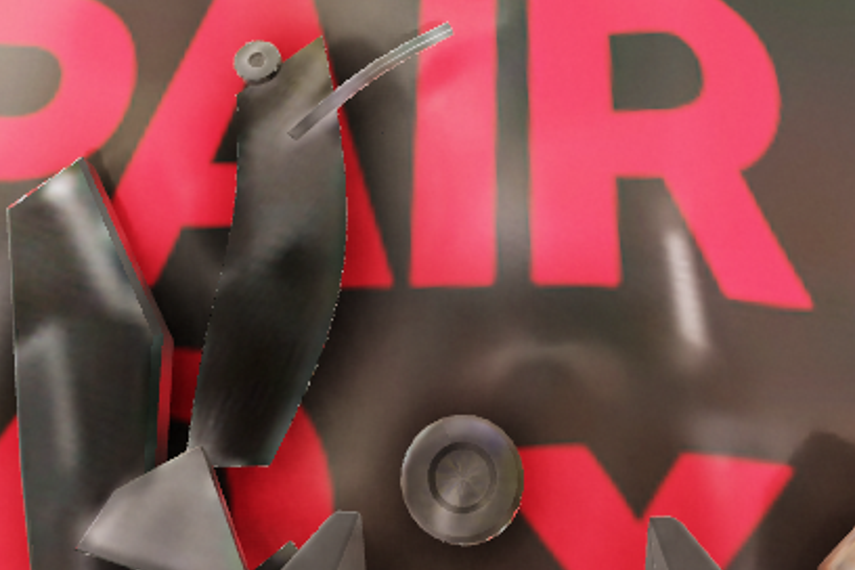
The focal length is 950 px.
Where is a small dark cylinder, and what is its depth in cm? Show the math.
Position in the image: (483, 493)
Edge pixels: (462, 415), (462, 544)
Size in the image = 544 − 415 = 129 px
True size ≈ 1.6 cm
Depth = focal length × true size / size in the image = 950 × 1.6 / 129 = 11.8 cm
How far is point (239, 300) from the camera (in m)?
0.133
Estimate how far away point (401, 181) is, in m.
0.155
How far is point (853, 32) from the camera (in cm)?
16.0
